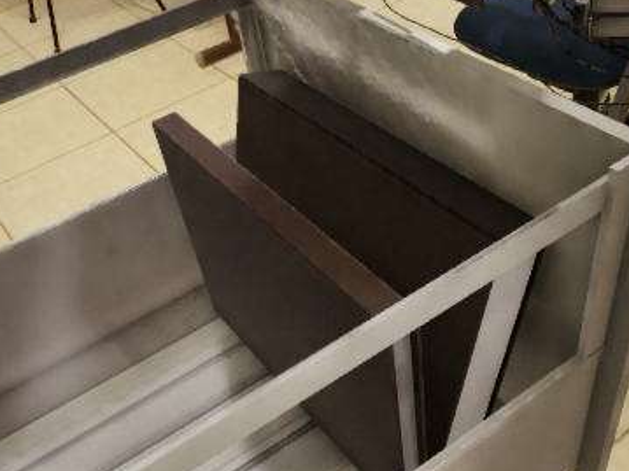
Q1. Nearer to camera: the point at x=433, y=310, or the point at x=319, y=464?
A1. The point at x=433, y=310

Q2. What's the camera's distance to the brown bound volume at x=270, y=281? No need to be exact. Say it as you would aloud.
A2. Fifty-three centimetres

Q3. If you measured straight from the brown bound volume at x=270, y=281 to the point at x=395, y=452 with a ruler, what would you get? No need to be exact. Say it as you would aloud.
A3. Fifteen centimetres

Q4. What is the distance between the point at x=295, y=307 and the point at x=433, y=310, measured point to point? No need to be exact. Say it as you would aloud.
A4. Eighteen centimetres

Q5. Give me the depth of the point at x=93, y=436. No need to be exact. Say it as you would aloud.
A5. Sixty-three centimetres

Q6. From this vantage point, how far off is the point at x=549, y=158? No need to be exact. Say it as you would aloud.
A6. Forty-three centimetres

